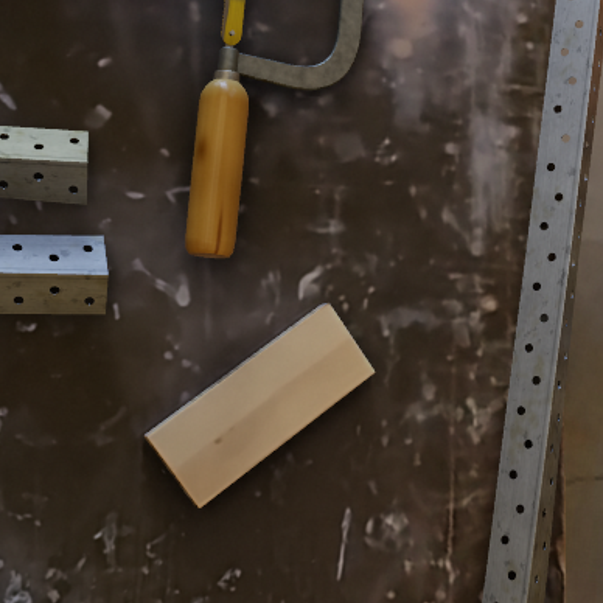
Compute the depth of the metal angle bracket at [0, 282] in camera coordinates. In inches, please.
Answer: 28.1 in
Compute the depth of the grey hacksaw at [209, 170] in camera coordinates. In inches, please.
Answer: 28.8 in
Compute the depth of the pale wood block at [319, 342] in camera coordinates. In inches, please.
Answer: 29.6 in
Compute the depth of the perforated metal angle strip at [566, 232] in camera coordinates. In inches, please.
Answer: 31.0 in
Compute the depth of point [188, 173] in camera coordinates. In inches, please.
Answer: 29.8 in
